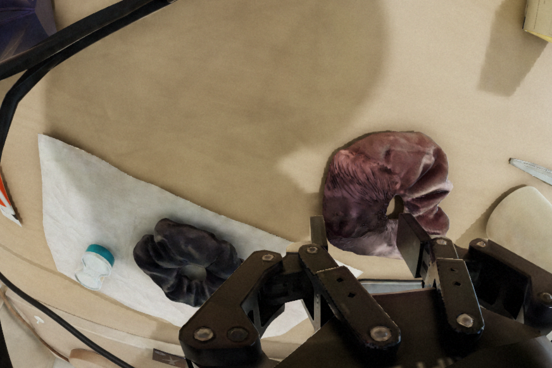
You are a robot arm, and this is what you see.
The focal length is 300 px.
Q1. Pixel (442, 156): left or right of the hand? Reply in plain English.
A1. In this image, pixel (442, 156) sits on the gripper's right.

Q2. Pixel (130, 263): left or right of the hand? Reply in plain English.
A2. In this image, pixel (130, 263) sits on the gripper's left.

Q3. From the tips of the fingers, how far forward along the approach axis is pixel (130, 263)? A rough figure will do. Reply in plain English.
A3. For the fingertips to be even with pixel (130, 263), the arm must advance 4 centimetres.

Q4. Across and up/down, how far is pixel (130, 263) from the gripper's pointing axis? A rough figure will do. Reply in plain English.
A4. The alignment correction needed for pixel (130, 263) in the end effector's frame is 19 centimetres to the left and 6 centimetres down.

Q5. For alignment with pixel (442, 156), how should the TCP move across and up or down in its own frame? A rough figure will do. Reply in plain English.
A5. To line the gripper up with pixel (442, 156) in its own frame, it should move 5 centimetres to the right and 4 centimetres up.

